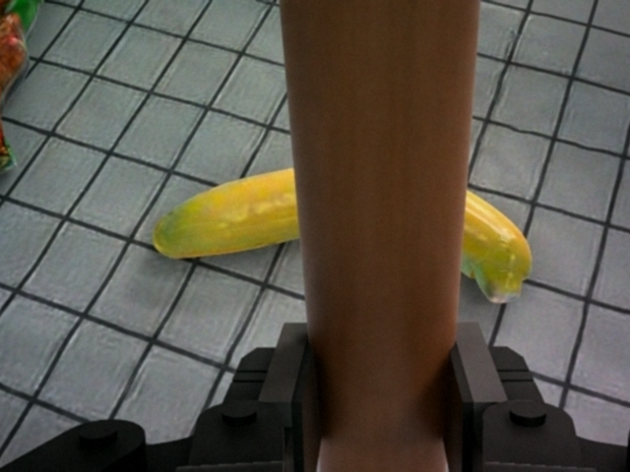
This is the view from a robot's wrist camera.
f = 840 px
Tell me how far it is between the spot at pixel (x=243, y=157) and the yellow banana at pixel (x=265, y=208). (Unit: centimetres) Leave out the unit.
6.1
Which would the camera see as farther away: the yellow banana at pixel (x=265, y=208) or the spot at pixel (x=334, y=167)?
yellow banana at pixel (x=265, y=208)
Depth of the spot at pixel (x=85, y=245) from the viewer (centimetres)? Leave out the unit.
43.5
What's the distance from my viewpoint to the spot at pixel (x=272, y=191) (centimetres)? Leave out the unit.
41.6
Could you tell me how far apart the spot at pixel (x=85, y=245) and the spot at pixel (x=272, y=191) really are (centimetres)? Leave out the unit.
10.3
